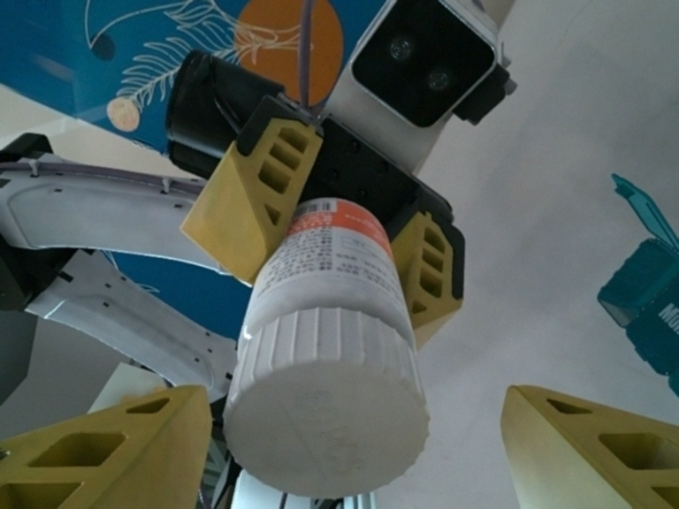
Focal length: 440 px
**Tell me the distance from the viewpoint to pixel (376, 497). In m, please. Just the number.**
0.400

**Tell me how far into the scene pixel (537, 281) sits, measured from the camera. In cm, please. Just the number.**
30.6

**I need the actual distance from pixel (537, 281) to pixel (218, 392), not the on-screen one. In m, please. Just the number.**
0.323

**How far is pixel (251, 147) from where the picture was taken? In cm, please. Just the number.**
13.6

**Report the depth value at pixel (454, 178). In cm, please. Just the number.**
51.7

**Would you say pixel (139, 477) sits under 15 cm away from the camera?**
yes

